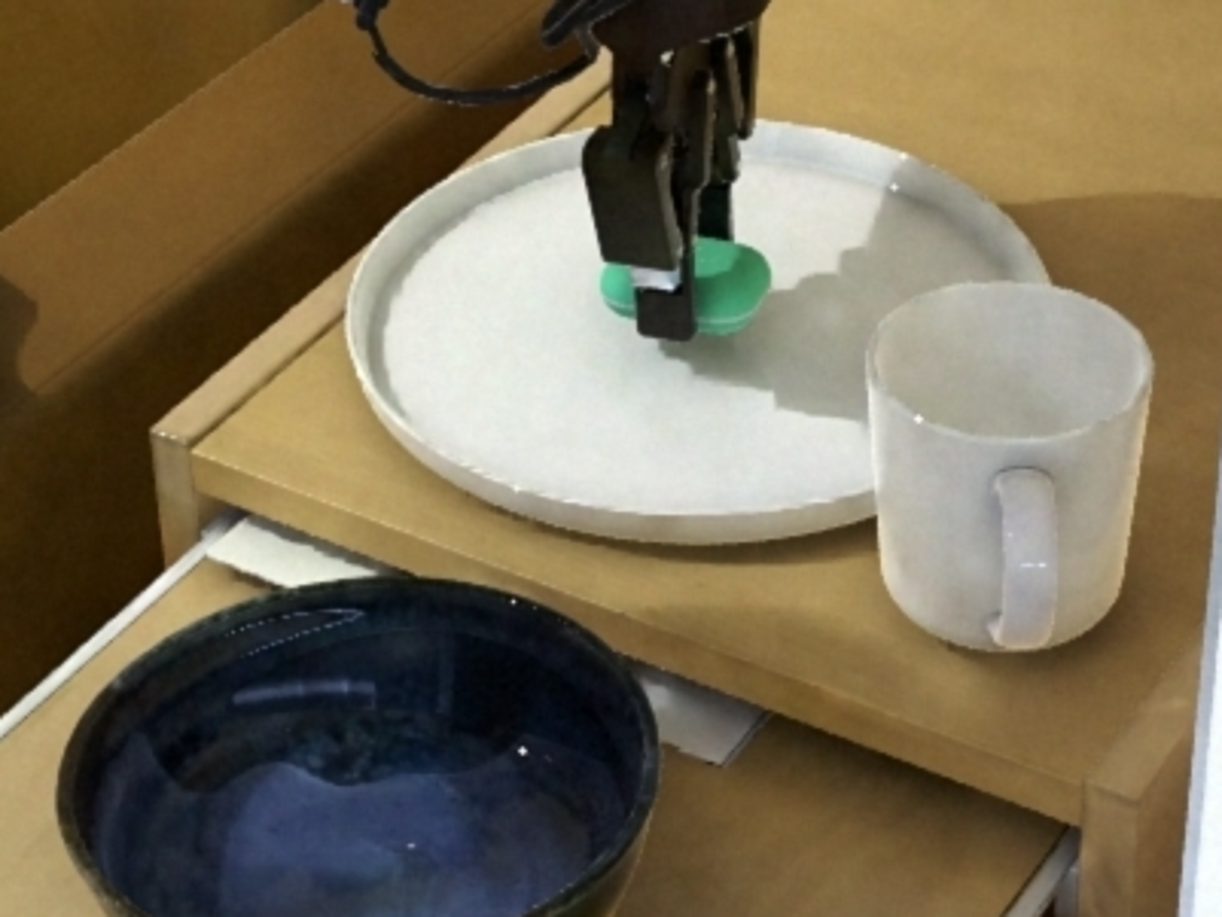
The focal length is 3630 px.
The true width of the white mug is 8 centimeters.
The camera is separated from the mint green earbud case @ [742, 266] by 133 centimeters.
